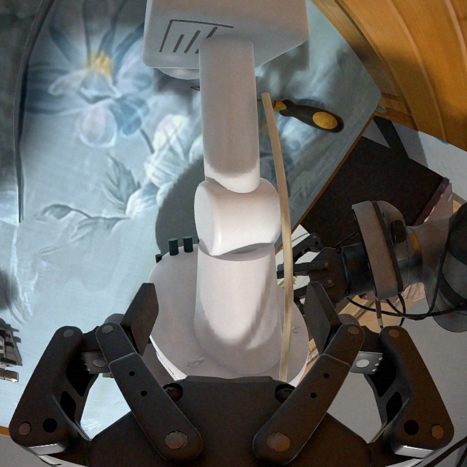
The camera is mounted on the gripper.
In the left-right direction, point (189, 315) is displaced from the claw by 37 millimeters to the left.
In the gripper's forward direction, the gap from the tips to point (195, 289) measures 72 millimeters.
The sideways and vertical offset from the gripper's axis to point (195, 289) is 36 millimeters to the left and 53 millimeters down.
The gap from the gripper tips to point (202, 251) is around 30 millimeters.
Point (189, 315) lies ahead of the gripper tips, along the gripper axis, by 37 millimeters.
